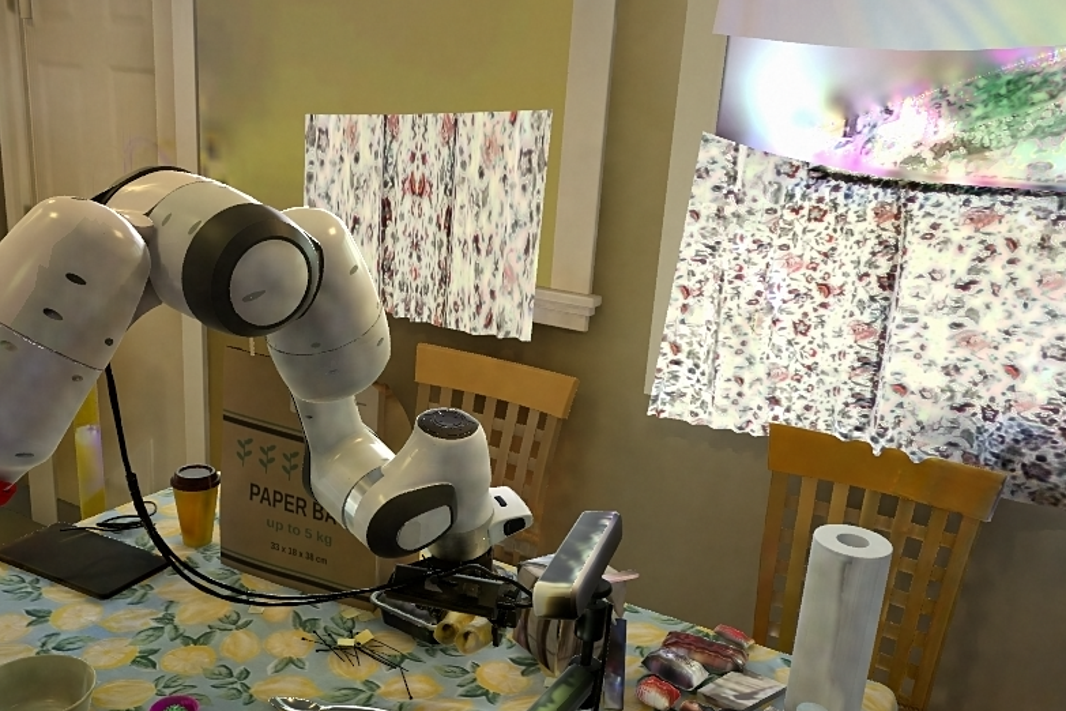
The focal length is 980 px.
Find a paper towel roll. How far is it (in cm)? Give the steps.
Position in the image: (824, 677)
Opposite edges: (798, 625), (875, 641)
Size in pixels = √((875 − 798)² + (641 − 625)²) = 79 px
Actual size ≈ 9.7 cm
Distance from the camera = focal length × actual size ÷ size in pixels = 980 × 9.7 ÷ 79 = 120.3 cm
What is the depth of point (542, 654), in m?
1.43
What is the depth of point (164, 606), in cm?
150.7
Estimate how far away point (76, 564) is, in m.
1.59
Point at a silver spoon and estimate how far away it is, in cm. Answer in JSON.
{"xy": [308, 707], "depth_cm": 129.3}
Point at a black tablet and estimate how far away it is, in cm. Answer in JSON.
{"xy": [72, 567], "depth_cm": 158.6}
